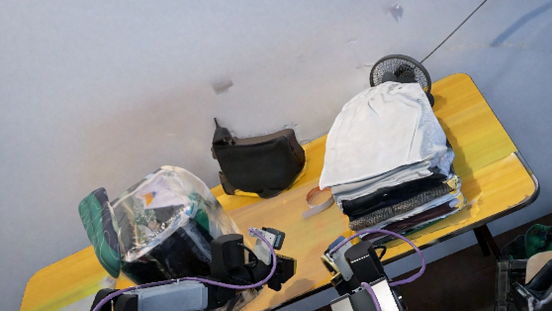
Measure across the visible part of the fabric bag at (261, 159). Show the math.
Physical span ≈ 26.3 cm
Edge pixels: (212, 155), (304, 164)
Apparent span = √((304 − 212)² + (164 − 155)²) = 92 px
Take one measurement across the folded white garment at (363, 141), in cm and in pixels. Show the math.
Physical span ≈ 26.6 cm
Edge pixels: (324, 155), (436, 118)
Apparent span = √((436 − 324)² + (155 − 118)²) = 118 px
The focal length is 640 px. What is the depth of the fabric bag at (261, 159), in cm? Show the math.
Distance = focal length × physical span / apparent span = 640 × 26.3 / 92 = 183.0 cm
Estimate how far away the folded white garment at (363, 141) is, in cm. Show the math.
Distance = focal length × physical span / apparent span = 640 × 26.6 / 118 = 144.3 cm
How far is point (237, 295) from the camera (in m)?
1.549
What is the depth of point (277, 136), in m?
1.768
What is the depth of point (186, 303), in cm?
125.6
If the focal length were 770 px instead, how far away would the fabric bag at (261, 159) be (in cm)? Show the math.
Distance = focal length × physical span / apparent span = 770 × 26.3 / 92 = 220.1 cm
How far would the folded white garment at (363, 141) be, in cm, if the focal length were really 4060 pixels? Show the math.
Distance = focal length × physical span / apparent span = 4060 × 26.6 / 118 = 915.2 cm
